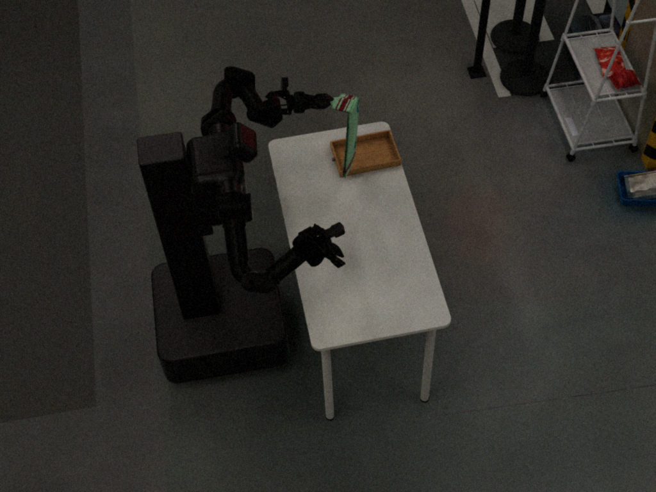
Q: what's the real distance point (x=248, y=412) to the post at (x=537, y=11)
Report lengths in meters.
A: ~2.81 m.
Q: what's the real distance the rack at (x=591, y=109) to the bag at (x=630, y=76)
Report lengths in meters.
A: ~0.26 m.
Q: what's the real distance point (x=464, y=170) to the hand towel at (x=350, y=145)
Report lengths in meters.
A: ~1.46 m.
Q: what's the real distance point (x=327, y=264) to point (x=95, y=284)
Report lengths in meters.
A: ~1.55 m.
Q: what's the real distance point (x=139, y=355) to point (x=457, y=331)
Report lengths in meters.
A: ~1.62 m.
Q: Which is farther out, the bag at (x=630, y=76) or the hand towel at (x=350, y=145)?
A: The bag.
Q: Depth estimate for the rack at (x=591, y=109), please. Report lengths in meters.
A: ~5.34 m.
Q: Is the post at (x=537, y=11) less than 2 m out from the lens? True or false?
A: False.
